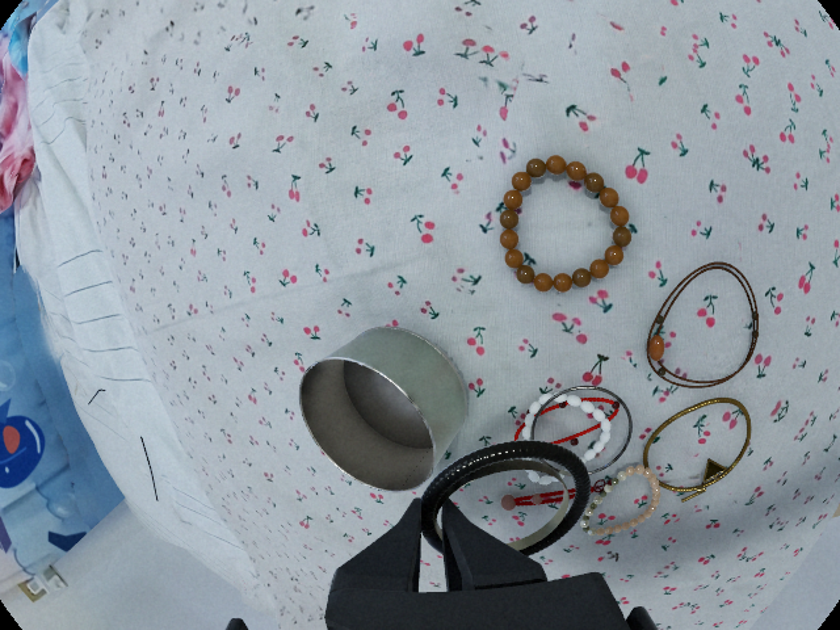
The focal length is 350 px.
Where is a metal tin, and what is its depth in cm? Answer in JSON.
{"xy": [358, 391], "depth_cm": 26.0}
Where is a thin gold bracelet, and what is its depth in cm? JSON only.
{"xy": [715, 467], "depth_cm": 15.4}
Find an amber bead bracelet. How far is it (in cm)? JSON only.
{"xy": [519, 179], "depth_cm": 16.2}
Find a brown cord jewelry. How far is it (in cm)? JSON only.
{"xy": [658, 348], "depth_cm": 16.0}
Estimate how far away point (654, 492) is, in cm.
17.7
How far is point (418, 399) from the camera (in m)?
0.178
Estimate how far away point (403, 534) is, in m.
0.098
